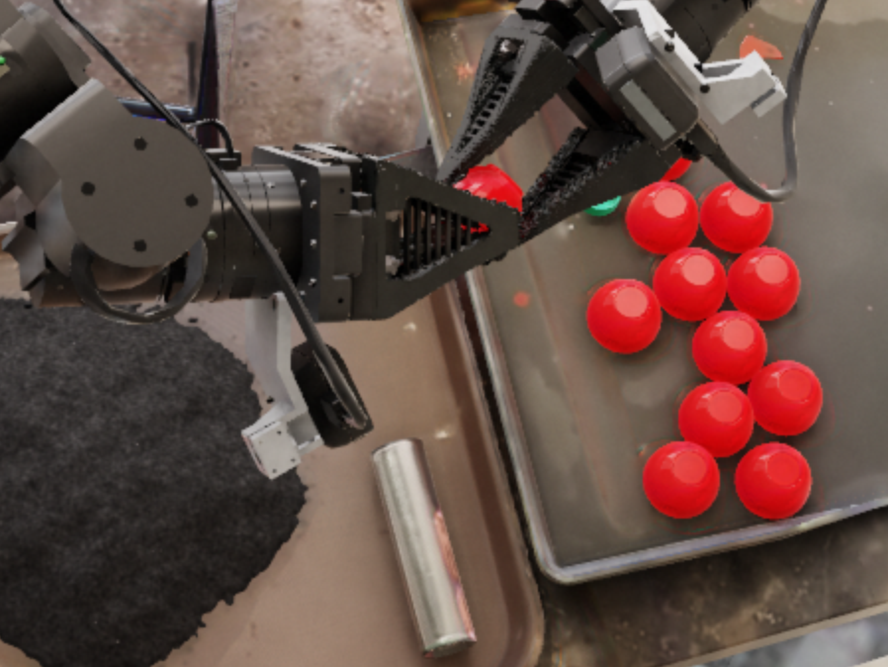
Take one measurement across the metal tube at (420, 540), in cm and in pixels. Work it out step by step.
Physical size ~ 11.3 cm
Edge pixels: (394, 441), (450, 654)
Size in pixels = sqrt((450 - 394)**2 + (654 - 441)**2) = 220 px
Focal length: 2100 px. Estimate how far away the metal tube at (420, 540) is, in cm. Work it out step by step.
Depth = focal length * physical size / size in pixels = 2100 * 11.3 / 220 = 107.9 cm
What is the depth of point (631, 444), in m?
1.145
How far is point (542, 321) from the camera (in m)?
1.165
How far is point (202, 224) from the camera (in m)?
0.784
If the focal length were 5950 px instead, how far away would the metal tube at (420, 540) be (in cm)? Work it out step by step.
Depth = focal length * physical size / size in pixels = 5950 * 11.3 / 220 = 305.6 cm
